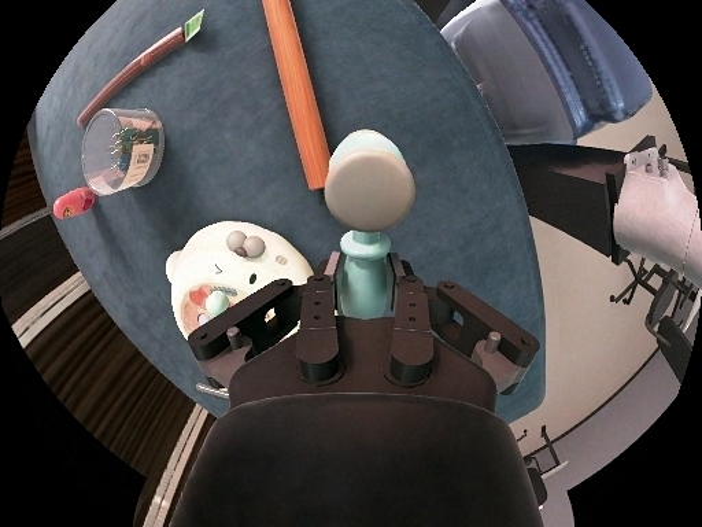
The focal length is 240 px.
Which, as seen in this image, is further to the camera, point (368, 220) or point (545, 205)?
point (545, 205)

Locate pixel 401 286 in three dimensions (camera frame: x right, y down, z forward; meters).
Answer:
(0.023, 0.011, 0.111)

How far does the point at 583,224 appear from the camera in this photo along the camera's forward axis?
293 millimetres

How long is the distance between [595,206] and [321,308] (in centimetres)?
44.6

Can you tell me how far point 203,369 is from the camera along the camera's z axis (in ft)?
0.246

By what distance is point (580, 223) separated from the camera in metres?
0.300

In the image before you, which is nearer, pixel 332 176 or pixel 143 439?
pixel 332 176

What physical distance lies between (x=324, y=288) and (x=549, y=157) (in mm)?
553

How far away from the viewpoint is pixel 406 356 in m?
0.060

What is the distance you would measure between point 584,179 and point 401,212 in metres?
0.398

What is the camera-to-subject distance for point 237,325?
0.278ft

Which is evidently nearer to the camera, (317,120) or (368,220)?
(368,220)

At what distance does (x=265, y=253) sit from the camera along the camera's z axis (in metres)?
0.223

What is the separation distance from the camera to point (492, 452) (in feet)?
0.074

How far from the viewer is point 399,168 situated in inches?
3.07

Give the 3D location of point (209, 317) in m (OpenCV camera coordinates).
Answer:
(-0.159, 0.061, 0.236)

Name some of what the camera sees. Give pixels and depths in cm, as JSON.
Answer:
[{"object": "clear round box", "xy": [119, 161], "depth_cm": 14.2}, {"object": "brown wooden stick", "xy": [302, 95], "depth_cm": 16.6}, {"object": "teal toy hammer", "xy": [377, 198], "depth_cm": 8.5}]

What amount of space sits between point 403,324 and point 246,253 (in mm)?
181
